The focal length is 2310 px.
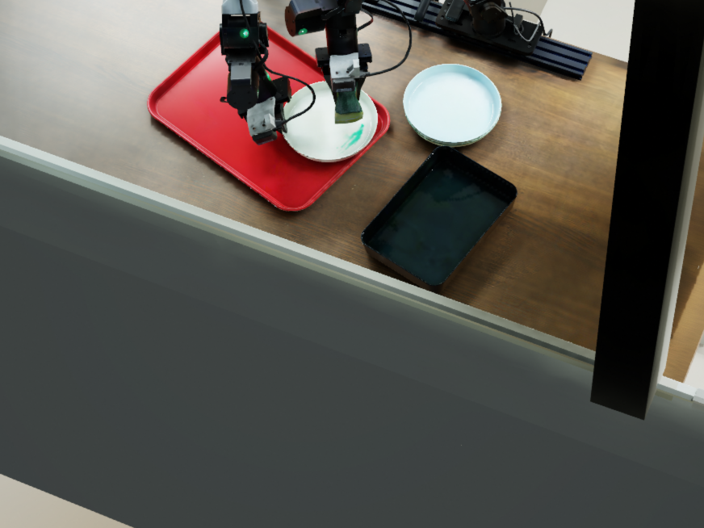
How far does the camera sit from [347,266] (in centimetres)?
379.9

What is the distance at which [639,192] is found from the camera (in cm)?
311.5

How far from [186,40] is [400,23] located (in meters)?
0.42

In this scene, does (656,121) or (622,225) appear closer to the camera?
(656,121)

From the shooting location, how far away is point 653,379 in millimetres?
3556

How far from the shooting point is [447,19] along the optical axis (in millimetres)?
4458

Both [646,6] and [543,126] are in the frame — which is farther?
[543,126]

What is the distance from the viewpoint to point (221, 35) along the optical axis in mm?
4184

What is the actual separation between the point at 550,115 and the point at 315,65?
1.515ft

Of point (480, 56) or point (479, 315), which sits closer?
point (479, 315)

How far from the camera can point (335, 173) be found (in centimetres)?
432.6

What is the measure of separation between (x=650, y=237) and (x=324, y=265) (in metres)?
0.74

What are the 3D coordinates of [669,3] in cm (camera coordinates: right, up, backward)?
(37.9, 31.0, -276.0)

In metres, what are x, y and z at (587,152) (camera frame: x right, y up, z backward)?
(0.440, 0.208, -4.334)

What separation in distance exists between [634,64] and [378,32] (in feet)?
5.42

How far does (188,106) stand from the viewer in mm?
4418

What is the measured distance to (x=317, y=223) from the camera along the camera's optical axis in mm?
4273

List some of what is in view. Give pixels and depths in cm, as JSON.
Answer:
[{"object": "pale blue plate", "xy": [442, 118], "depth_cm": 437.1}, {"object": "black tray", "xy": [445, 219], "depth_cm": 425.7}]
